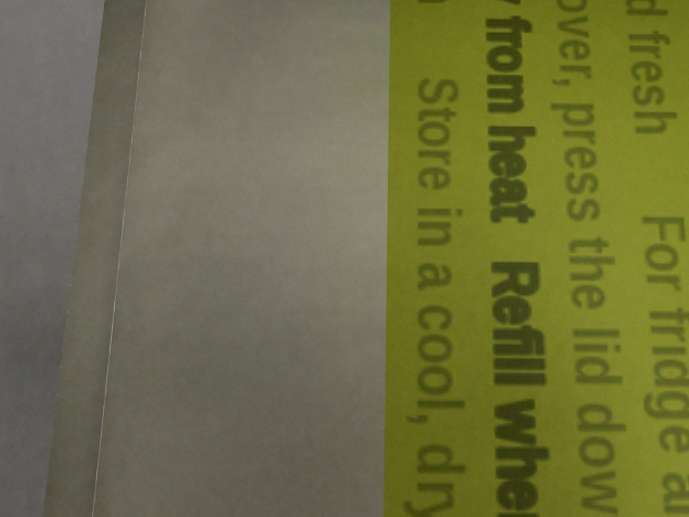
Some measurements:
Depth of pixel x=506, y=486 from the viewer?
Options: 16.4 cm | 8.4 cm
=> 8.4 cm
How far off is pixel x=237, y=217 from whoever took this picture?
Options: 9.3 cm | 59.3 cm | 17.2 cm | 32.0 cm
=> 9.3 cm
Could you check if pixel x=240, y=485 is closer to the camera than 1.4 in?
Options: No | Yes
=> No
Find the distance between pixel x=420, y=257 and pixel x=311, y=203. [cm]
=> 1.1 cm
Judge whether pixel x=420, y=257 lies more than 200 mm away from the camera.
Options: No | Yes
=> No
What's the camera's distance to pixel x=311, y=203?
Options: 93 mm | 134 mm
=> 93 mm
